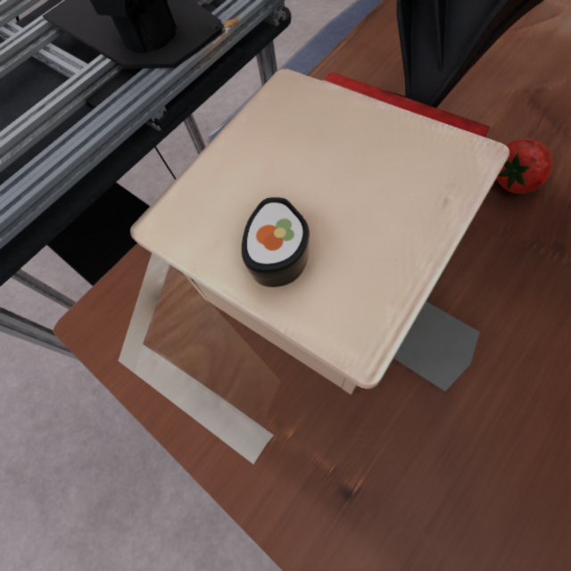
whats closer to the camera point (211,19) or the beige drawer box located at (354,154)
Answer:
beige drawer box located at (354,154)
whats closer to the camera point (227,176) or point (76,298)
Answer:
point (227,176)
whats closer to the camera point (189,228) or point (156,304)
Answer:
point (189,228)
how far between the beige drawer box located at (354,154) and point (156,304)
[cm] A rough figure will do.
Answer:
20
How far does the camera sit from point (569,401) in cm? A rough figure will do.
Answer:
24
Looking at this photo, what's the depth of point (449,537) in cm? A rough figure will do.
Answer:
22
distance point (449,537) and point (76,298)
[cm] A rough figure will do.
Answer:
117
